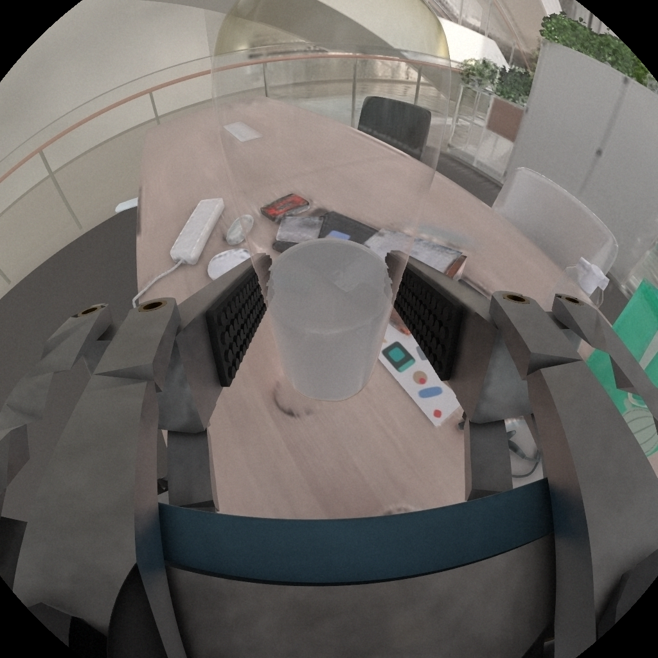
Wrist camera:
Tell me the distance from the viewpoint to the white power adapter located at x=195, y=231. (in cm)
59.4 centimeters
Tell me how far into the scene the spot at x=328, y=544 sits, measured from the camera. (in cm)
1.5 centimeters
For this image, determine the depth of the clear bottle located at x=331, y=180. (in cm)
5.1 centimeters
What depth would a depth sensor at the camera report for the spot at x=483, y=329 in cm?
5.0 centimeters
